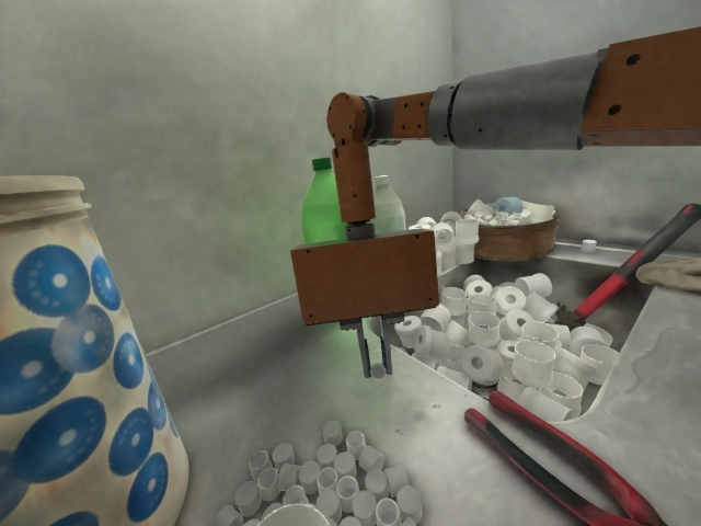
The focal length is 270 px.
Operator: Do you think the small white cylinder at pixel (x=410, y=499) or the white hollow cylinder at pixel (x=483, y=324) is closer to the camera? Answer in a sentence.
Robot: I'd say the small white cylinder.
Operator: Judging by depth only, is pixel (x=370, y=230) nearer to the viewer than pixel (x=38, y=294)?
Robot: No
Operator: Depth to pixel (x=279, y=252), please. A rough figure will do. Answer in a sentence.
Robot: The camera is 0.65m from pixel (x=279, y=252).
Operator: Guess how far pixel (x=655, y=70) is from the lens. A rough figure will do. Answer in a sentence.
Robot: It's roughly 0.14m from the lens.
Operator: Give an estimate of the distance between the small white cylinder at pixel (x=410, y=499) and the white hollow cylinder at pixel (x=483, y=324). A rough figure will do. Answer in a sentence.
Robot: My estimate is 0.40m.
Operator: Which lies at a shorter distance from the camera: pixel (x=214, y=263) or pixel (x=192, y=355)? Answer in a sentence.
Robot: Pretty sure it's pixel (x=192, y=355).
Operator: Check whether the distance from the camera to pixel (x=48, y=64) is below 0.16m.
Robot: No
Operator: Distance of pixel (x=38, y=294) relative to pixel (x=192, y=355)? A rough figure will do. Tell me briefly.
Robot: Looks like 0.38m.
